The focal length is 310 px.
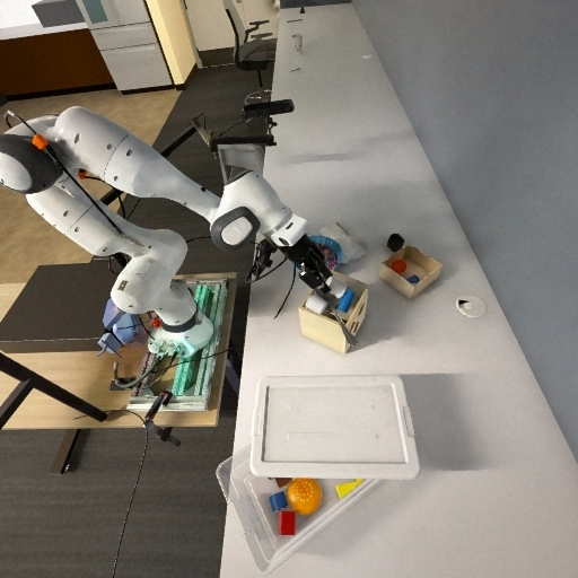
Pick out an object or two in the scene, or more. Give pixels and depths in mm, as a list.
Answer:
- toy bun (306, 501): 670 mm
- white lid (367, 414): 672 mm
- clear plastic box (260, 518): 678 mm
- open wooden box (417, 261): 1053 mm

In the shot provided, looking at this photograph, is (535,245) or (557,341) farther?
(535,245)

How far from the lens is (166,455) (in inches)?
69.66

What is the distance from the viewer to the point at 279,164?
1.542 meters

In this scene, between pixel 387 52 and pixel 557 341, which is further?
pixel 387 52

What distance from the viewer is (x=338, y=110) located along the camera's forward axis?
183.6 centimetres

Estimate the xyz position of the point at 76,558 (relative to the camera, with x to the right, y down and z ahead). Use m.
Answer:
(-1.032, 1.305, 1.526)

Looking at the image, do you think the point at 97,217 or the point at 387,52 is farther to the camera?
the point at 387,52

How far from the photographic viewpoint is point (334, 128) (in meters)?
1.707

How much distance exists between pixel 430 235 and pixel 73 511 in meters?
2.190

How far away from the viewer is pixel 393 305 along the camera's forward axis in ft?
3.202

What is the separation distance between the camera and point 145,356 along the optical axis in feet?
3.464

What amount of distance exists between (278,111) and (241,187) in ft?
1.942

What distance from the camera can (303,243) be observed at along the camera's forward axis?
29.10 inches

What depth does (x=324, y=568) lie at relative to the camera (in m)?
0.620

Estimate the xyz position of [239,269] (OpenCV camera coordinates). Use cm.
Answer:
(-40.4, -16.3, 259.0)

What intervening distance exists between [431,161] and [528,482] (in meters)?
1.222

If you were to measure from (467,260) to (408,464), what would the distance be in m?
0.727
